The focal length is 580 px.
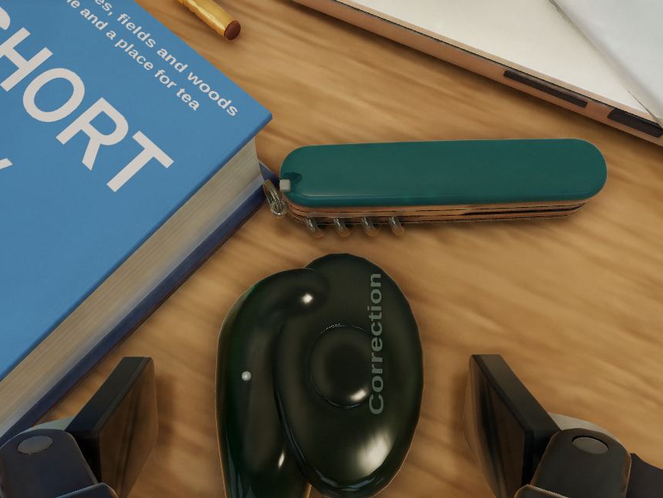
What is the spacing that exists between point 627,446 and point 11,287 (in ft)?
0.515

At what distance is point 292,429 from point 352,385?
17 mm

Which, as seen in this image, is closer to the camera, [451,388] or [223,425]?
[223,425]

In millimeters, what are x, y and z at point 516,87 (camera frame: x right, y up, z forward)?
(56, 49, 180)

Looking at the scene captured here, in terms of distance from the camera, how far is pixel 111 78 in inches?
5.64

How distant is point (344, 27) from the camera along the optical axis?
192mm

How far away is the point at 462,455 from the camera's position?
0.153m

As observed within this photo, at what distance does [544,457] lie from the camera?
91mm

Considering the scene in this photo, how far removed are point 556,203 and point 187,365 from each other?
10.9 centimetres

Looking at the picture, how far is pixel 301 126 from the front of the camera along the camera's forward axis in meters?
0.181

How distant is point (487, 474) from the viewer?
121 mm

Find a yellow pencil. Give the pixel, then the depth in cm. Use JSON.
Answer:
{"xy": [223, 19], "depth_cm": 18.3}

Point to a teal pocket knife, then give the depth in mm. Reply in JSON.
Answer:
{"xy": [340, 196], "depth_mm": 153}

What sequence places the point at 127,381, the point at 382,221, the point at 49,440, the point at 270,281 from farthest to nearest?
the point at 382,221 → the point at 270,281 → the point at 127,381 → the point at 49,440

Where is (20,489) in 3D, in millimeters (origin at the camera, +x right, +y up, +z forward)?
(-43, -33, 79)

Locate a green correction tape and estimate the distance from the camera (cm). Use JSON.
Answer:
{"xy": [343, 339], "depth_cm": 14.1}

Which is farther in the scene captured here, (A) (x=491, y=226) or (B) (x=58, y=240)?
(A) (x=491, y=226)

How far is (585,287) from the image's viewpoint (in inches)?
6.62

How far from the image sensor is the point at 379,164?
156mm

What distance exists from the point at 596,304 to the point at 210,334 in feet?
0.356
